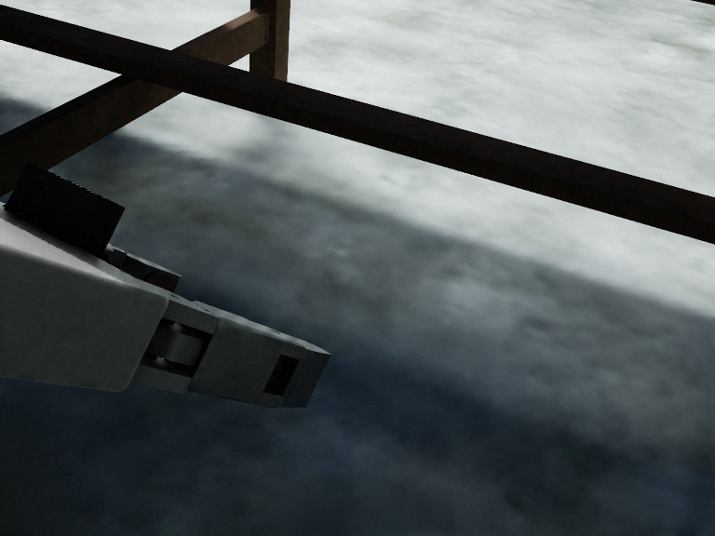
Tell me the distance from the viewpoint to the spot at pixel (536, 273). Roughly 136.3 cm from the viewpoint.
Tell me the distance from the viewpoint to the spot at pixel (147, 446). Roughly 98.2 cm from the viewpoint.
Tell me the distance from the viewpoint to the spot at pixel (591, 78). Roughly 212.8 cm from the viewpoint.
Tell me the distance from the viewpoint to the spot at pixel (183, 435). Roughly 100.1 cm from the viewpoint.
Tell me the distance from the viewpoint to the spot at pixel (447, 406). Roughly 108.5 cm from the viewpoint.
